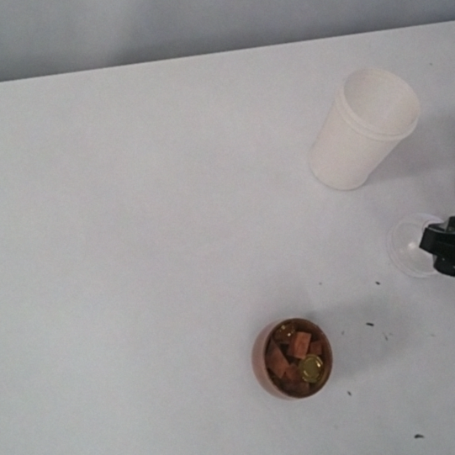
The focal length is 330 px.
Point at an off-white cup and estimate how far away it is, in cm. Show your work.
Location: (374, 104)
Edges: (313, 172), (402, 79)
Apparent size = √((402 - 313)² + (172 - 79)²) = 129 px
Real size ≈ 16.7 cm
Distance from the camera = focal length · real size / apparent size = 330 · 16.7 / 129 = 42.7 cm
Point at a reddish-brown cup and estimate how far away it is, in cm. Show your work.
Location: (261, 374)
Edges: (250, 359), (332, 359)
Apparent size = 332 - 250 = 82 px
Real size ≈ 8.0 cm
Distance from the camera = focal length · real size / apparent size = 330 · 8.0 / 82 = 32.2 cm
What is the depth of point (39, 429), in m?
0.310
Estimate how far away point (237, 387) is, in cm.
35.3
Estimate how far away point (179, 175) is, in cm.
45.4
